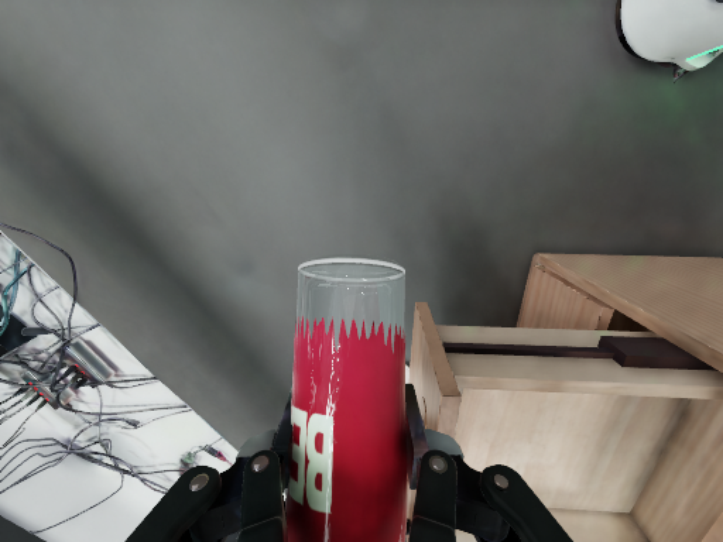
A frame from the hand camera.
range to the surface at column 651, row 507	35.1 cm
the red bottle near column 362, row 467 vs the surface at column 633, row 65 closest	The red bottle near column 362, row 467
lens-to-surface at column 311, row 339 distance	11.4 cm
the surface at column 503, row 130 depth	41.5 cm
